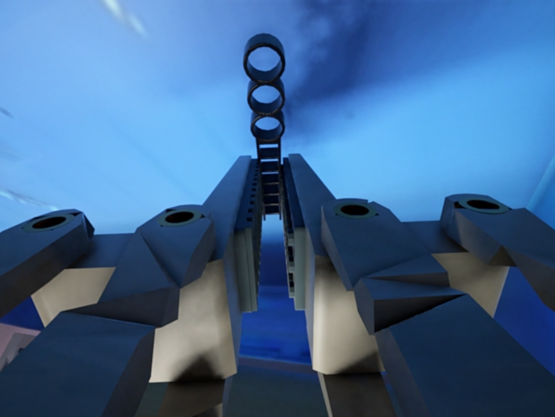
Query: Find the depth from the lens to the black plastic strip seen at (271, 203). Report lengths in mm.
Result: 110 millimeters
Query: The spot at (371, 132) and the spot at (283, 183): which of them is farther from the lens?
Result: The spot at (371, 132)
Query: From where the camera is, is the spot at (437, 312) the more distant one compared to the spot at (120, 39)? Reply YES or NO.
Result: NO
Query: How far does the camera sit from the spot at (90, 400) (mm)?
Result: 18 millimeters
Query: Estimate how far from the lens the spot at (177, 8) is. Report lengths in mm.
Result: 85 millimeters
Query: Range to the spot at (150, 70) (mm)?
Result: 103 millimeters
